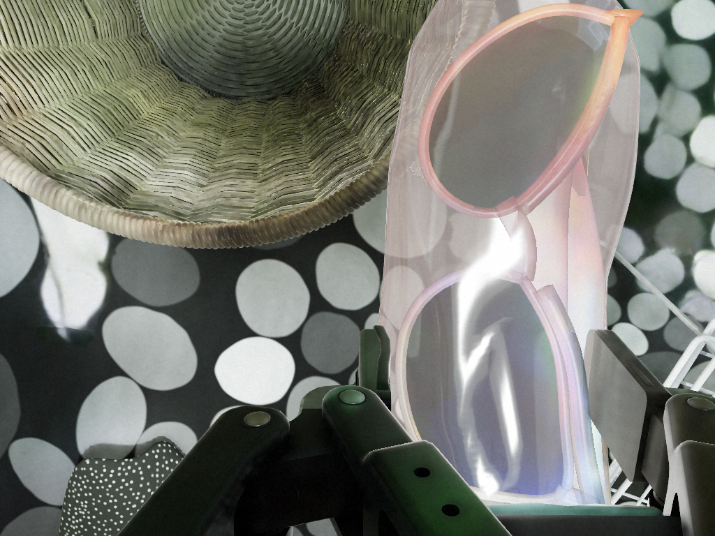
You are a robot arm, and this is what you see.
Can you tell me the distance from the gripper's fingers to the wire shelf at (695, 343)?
about 0.341 metres

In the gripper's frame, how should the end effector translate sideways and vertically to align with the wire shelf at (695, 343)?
0.203 metres to the right and 0.107 metres down

